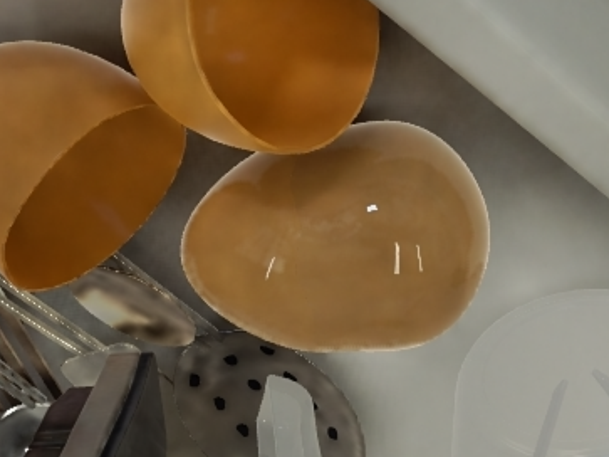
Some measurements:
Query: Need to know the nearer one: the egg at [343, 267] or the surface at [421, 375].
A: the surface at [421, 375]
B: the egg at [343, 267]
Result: B
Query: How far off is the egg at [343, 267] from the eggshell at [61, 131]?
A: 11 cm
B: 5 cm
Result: B
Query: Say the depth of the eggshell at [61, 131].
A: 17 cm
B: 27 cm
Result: A
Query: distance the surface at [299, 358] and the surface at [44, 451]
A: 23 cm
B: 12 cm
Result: B
